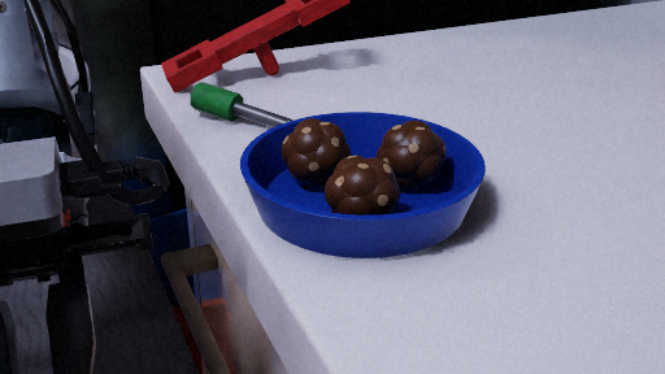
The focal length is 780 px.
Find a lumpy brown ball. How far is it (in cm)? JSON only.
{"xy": [413, 166], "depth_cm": 33.9}
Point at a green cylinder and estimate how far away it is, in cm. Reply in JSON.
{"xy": [217, 101], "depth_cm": 42.6}
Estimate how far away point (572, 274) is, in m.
0.30
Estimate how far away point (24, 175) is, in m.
0.26
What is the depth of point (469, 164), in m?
0.35
